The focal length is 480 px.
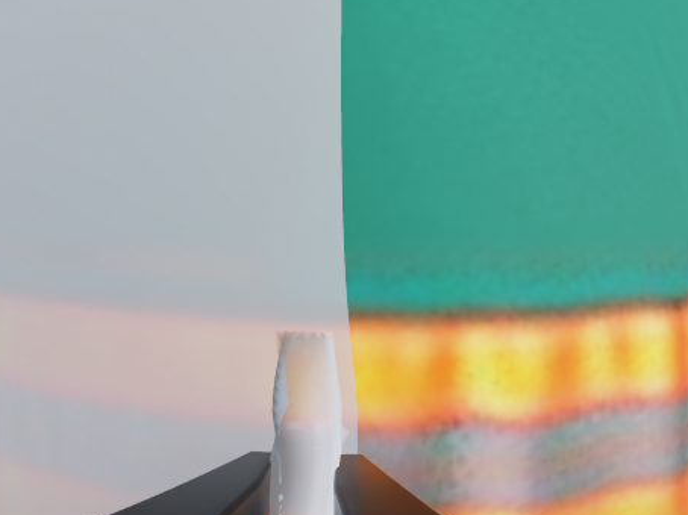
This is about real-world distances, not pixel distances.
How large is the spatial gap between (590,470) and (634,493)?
0.041ft

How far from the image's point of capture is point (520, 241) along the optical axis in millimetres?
80

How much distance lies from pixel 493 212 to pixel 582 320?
2.5 cm

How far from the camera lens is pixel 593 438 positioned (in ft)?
0.244

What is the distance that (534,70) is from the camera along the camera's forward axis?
8.5 centimetres

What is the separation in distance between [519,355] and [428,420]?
0.019m

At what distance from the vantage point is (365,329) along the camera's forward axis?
7.8 centimetres

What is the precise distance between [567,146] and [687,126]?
0.033 m

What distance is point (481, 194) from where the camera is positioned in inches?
3.20

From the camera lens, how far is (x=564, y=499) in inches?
2.87

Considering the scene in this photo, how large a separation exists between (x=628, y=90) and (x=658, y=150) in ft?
0.047

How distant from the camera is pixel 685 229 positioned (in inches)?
3.14

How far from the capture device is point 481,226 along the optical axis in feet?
0.264

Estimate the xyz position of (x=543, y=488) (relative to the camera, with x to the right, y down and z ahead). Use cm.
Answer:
(3.5, 4.2, 7.3)

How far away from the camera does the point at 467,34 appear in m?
0.086

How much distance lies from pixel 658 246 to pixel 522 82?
42 mm

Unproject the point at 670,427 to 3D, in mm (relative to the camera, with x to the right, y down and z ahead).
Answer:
(63, 34, 74)

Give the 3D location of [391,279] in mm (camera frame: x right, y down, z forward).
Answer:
(8, 4, 79)
